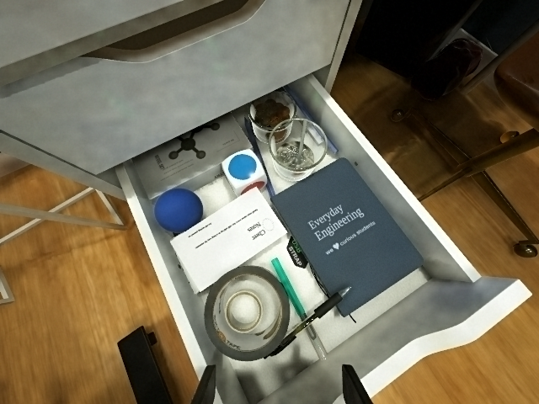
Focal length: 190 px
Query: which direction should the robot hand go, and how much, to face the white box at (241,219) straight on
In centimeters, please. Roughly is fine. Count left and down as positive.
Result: [4, -11]
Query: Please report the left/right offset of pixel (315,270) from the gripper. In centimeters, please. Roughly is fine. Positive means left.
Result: -5
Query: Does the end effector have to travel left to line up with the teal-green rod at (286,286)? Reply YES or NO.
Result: NO.
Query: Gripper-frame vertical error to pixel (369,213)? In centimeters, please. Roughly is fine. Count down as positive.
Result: -12
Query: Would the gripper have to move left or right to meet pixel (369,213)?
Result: right
